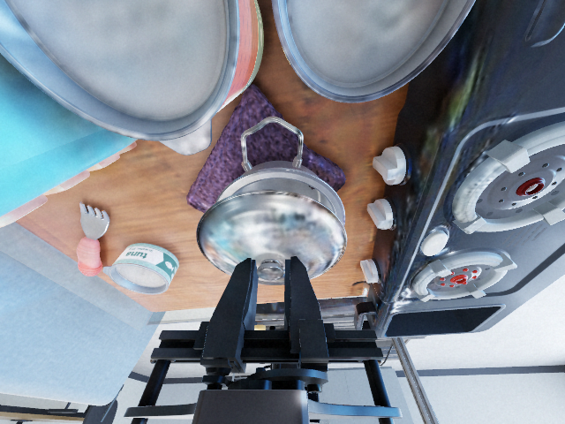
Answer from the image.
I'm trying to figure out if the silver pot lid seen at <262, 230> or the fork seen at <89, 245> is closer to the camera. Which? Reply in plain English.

Comparing how far the silver pot lid seen at <262, 230> and the fork seen at <89, 245> are from the camera, the nearer is the silver pot lid.

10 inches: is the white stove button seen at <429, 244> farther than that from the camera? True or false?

false

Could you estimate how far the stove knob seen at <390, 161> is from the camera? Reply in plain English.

The picture puts the stove knob seen at <390, 161> at a depth of 5.3 inches.

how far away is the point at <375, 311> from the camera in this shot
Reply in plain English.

The camera is separated from the point at <375, 311> by 10.4 inches.

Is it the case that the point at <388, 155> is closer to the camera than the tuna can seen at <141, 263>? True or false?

true

